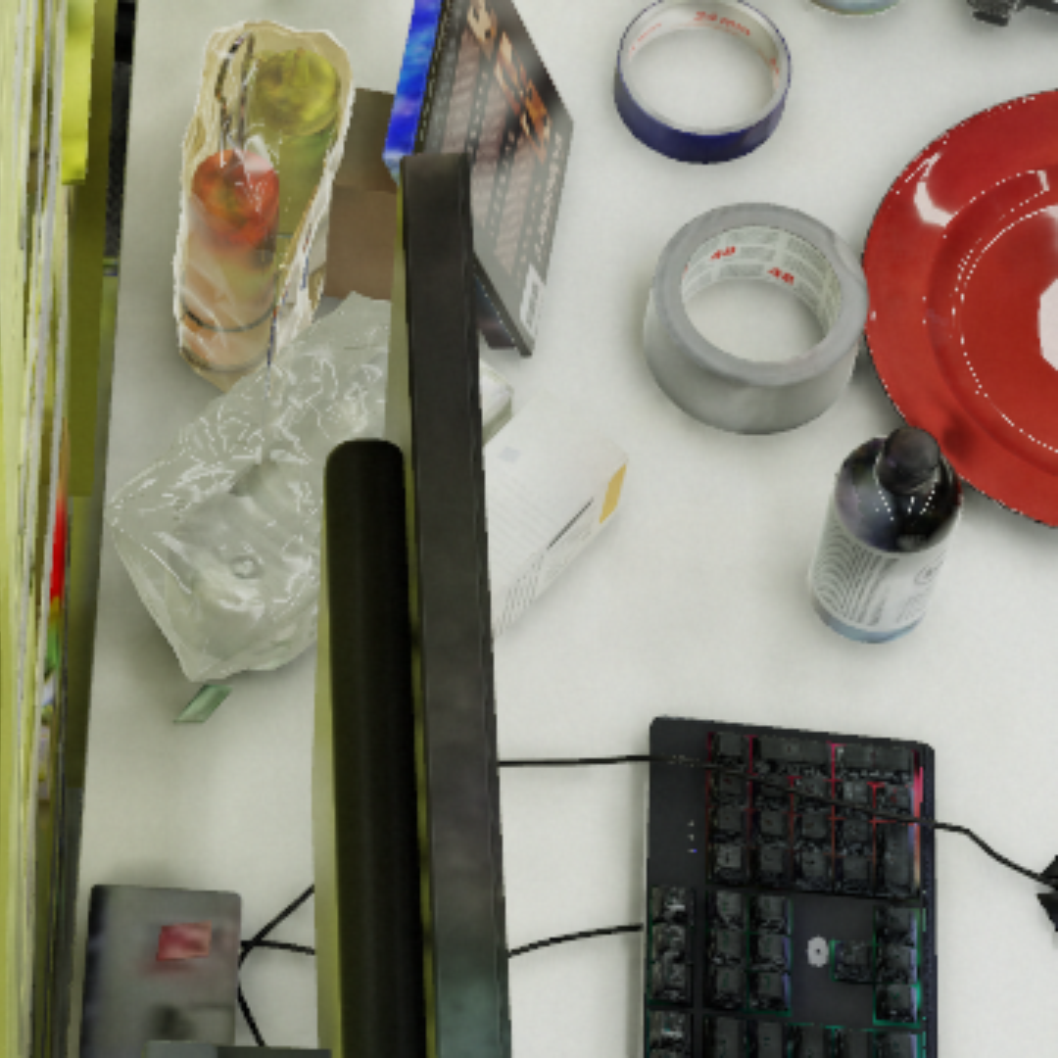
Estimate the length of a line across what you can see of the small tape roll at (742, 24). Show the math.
True size: about 8.7 cm
Edges: (614, 82), (790, 82)
Size in the image = 790 - 614 = 176 px
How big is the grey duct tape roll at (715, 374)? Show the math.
True size: about 11.4 cm
Edges: (726, 431), (783, 205)
Size in the image = sqrt((783 - 726)^2 + (431 - 205)^2) = 233 px
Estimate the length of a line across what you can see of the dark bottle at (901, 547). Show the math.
True size: about 6.0 cm
Edges: (823, 523), (946, 562)
Size in the image = sqrt((946 - 823)^2 + (562 - 523)^2) = 129 px
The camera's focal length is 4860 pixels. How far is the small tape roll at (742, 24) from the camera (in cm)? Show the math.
Depth = focal length * true size / size in the image = 4860 * 8.7 / 176 = 240.2 cm
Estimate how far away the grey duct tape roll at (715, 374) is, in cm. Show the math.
Depth = focal length * true size / size in the image = 4860 * 11.4 / 233 = 237.8 cm
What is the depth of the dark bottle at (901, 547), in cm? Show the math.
Depth = focal length * true size / size in the image = 4860 * 6.0 / 129 = 226.0 cm
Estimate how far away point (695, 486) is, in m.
2.336
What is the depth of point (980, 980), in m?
2.215
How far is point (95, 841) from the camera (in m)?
2.243
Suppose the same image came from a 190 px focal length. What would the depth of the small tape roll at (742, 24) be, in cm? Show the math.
Depth = focal length * true size / size in the image = 190 * 8.7 / 176 = 9.4 cm
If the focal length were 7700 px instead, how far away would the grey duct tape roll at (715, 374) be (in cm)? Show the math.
Depth = focal length * true size / size in the image = 7700 * 11.4 / 233 = 376.7 cm
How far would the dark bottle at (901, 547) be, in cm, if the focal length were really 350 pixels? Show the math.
Depth = focal length * true size / size in the image = 350 * 6.0 / 129 = 16.3 cm
